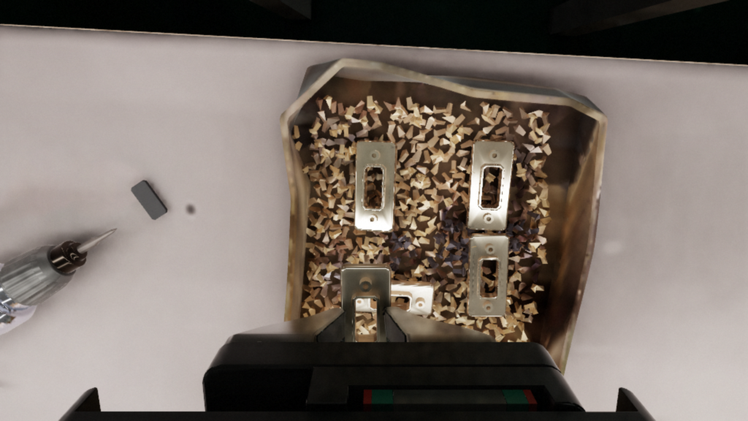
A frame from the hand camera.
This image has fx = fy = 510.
1. how wide would u say the loose plate seen at <499, 213> is
I need it in cm.
1.7 centimetres
2. Range to the loose plate seen at <499, 213> (cm)?
22.0 centimetres
3. What would the loose plate seen at <499, 213> measure tip to tip (cm)?
3.9 centimetres
4. distance from camera to the small dark grey block seen at <154, 211> (cm)?
24.0 centimetres
